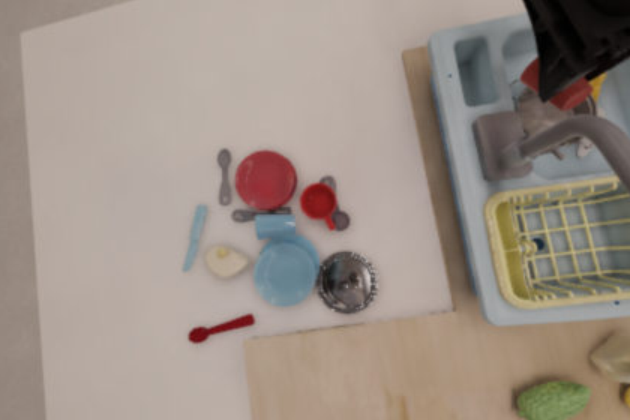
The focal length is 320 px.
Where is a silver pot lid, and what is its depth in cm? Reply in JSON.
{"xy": [354, 273], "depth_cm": 49.6}
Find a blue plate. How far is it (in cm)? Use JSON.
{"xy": [284, 281], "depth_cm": 50.7}
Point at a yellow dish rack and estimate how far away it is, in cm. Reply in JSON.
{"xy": [512, 279], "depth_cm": 40.6}
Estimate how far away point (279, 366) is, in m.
0.491
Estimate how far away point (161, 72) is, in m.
0.591
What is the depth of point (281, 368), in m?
0.491
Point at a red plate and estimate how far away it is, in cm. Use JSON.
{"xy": [260, 173], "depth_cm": 53.6}
